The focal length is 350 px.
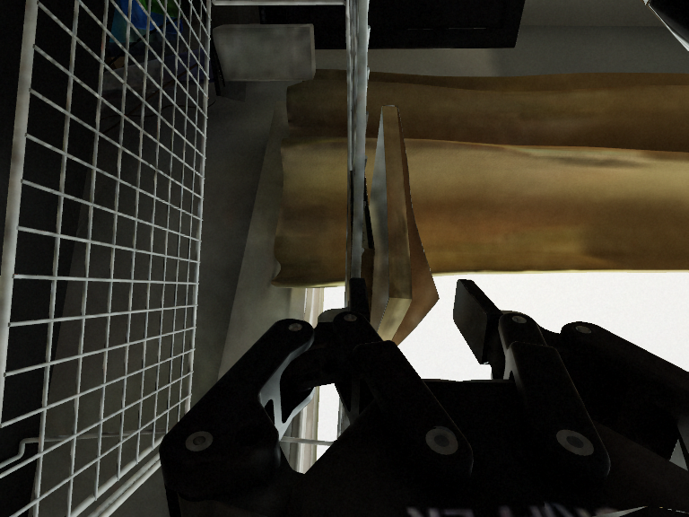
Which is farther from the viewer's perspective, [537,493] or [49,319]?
[49,319]

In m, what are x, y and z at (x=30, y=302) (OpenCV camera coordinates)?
(-0.370, 0.051, 0.416)

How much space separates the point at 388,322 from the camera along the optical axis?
19.2 centimetres

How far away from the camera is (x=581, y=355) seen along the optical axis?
11.2 centimetres

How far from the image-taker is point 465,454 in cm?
6.4

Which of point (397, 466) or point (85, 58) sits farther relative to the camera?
point (85, 58)

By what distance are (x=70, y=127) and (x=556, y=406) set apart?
61.0 cm

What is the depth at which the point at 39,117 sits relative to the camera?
42.7 cm

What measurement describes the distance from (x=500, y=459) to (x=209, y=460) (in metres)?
0.057

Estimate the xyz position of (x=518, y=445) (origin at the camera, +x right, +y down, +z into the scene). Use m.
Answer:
(0.037, 0.039, 0.074)

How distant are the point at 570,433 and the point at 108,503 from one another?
33.9cm

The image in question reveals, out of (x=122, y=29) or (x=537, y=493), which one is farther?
(x=122, y=29)

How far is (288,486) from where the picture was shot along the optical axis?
0.072m

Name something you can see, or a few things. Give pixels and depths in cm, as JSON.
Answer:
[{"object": "book", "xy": [405, 256], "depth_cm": 17.2}, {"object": "white wire shelf", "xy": [23, 73], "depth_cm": 20.2}, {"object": "grey box", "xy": [232, 41], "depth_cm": 73.7}]

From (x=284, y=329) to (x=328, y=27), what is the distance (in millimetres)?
958

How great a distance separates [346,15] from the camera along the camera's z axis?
474 mm

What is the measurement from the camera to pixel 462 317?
0.155m

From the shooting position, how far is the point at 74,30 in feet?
0.776
